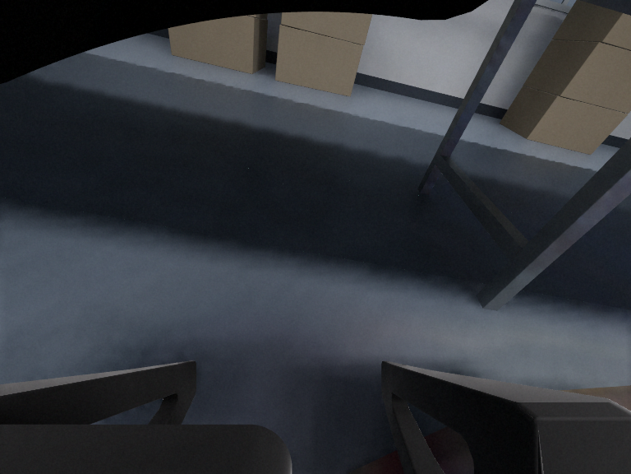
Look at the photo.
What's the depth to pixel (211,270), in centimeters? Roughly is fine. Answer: 55 cm
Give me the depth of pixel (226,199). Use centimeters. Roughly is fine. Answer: 76 cm
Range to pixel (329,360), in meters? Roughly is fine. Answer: 0.45 m
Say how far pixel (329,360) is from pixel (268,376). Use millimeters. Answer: 109 mm
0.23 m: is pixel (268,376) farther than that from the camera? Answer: yes
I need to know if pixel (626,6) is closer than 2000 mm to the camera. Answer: yes
